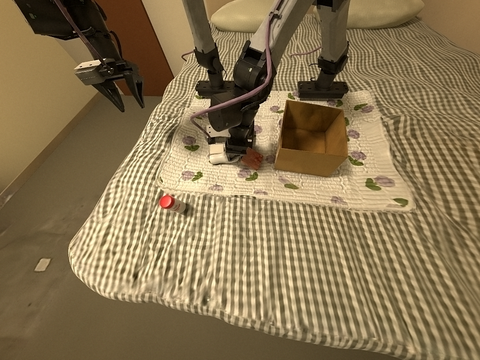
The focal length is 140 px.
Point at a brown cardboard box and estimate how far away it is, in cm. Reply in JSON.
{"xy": [315, 138], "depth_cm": 55.9}
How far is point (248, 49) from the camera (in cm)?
28.9
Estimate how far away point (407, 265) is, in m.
0.334
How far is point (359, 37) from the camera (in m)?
0.887
